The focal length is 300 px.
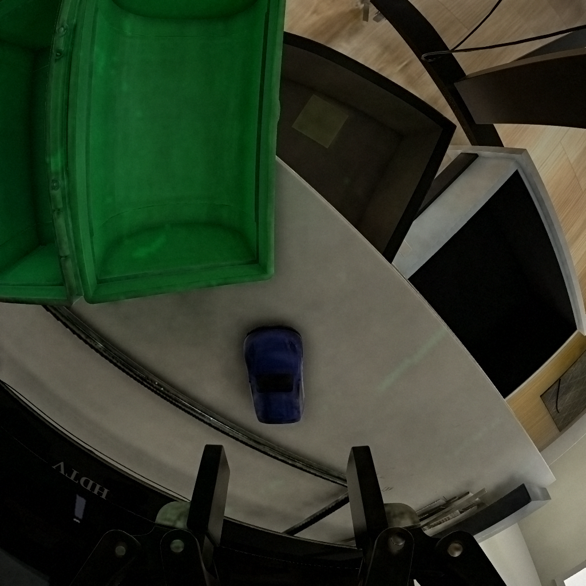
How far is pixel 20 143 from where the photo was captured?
0.101 metres

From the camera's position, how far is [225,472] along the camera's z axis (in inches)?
3.97

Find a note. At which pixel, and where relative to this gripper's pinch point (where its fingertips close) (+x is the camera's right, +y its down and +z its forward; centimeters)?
(316, 123), offset (2.8, -25.3, 18.1)

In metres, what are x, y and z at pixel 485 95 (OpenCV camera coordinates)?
(0.364, -0.373, 0.390)

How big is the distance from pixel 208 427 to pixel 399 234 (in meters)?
0.224

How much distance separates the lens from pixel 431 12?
1.537ft

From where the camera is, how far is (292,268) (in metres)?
0.152

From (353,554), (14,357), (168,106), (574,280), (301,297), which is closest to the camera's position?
(168,106)

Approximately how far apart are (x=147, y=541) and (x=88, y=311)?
0.149 metres

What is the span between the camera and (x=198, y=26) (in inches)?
3.61

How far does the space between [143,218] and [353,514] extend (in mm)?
152

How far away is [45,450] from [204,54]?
283 millimetres

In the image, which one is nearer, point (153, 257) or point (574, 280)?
point (153, 257)

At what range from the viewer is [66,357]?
18.1cm

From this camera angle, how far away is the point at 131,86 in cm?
9.2

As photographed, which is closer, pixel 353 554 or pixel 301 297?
pixel 301 297

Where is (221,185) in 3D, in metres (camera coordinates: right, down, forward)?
(-0.033, -0.050, 0.129)

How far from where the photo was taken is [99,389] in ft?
0.637
